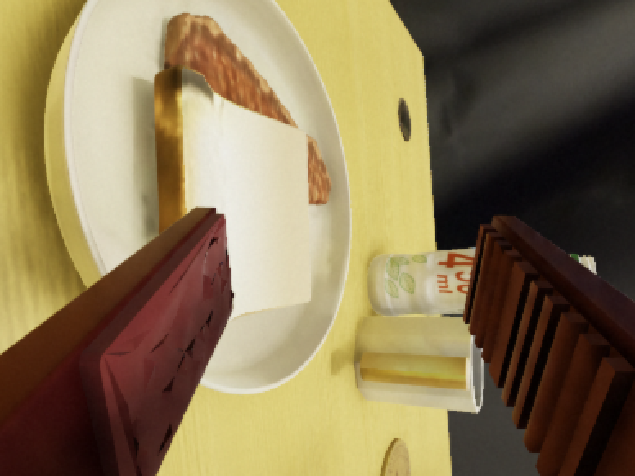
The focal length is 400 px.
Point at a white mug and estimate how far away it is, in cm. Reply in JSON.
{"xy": [450, 367], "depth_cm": 29.1}
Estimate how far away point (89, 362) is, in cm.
3.6
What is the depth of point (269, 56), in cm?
25.4
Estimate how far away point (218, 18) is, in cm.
21.9
